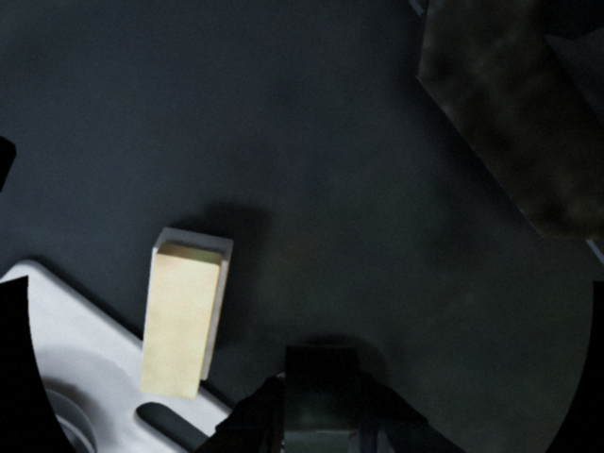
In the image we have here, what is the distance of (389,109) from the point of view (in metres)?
0.209

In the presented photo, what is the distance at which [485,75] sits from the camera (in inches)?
6.77

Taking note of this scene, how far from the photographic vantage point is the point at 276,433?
132 millimetres

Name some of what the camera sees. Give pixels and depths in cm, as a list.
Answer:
- yellow block (185, 343): 22.2 cm

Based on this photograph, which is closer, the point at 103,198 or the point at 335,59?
the point at 335,59

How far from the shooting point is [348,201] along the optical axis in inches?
8.95

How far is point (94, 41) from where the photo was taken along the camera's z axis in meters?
0.196

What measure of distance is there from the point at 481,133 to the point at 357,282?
98 mm

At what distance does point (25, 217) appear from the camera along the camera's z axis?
23.0 centimetres

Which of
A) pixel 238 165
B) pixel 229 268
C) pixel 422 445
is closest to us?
pixel 422 445

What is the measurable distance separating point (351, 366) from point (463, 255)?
126 mm

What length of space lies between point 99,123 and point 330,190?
4.05 inches

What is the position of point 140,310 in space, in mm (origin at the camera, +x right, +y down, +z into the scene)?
(-82, 43, 253)

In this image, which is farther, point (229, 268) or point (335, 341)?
point (335, 341)

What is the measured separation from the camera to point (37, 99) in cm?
20.6

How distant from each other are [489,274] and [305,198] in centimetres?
9.9

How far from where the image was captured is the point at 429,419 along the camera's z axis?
28.8 centimetres

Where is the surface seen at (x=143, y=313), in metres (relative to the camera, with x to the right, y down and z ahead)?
(-0.080, 0.044, 0.254)
